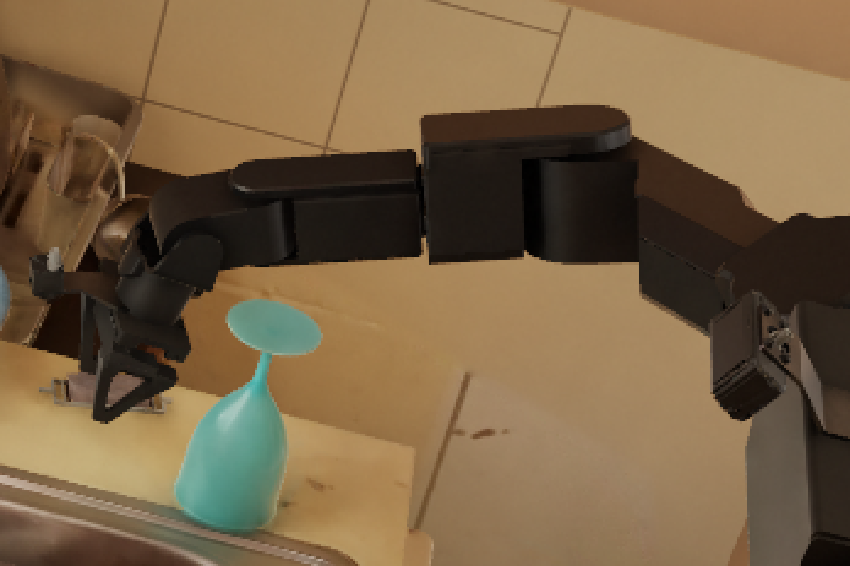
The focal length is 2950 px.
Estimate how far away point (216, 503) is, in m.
2.374
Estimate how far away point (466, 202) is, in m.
2.314
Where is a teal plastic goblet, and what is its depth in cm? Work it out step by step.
Pixel: (248, 427)
Opposite edges: (218, 526), (276, 301)
Size in the image = √((276 − 218)² + (526 − 301)²) = 232 px
Real size ≈ 18.9 cm
Depth = focal length × real size / size in the image = 2950 × 18.9 / 232 = 240.3 cm
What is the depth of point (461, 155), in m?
2.298
